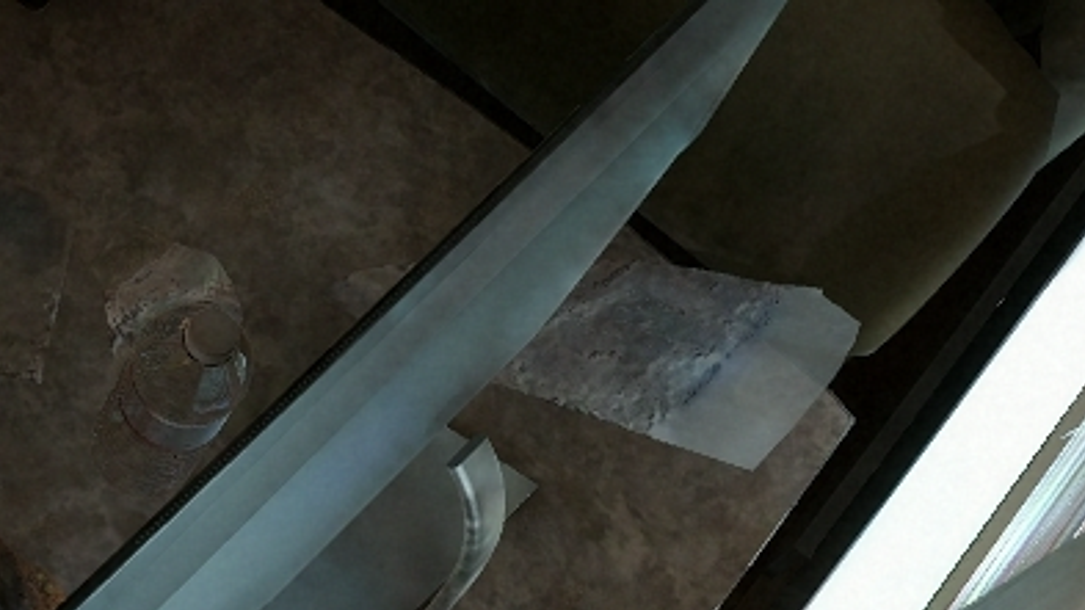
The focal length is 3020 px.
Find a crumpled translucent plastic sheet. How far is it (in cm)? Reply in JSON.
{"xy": [608, 362], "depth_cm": 184.1}
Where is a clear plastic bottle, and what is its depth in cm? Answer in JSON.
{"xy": [158, 456], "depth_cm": 169.5}
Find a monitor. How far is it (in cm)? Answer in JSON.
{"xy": [357, 462], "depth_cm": 153.7}
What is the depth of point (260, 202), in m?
1.845
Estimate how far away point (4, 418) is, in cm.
177.1
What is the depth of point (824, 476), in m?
2.504
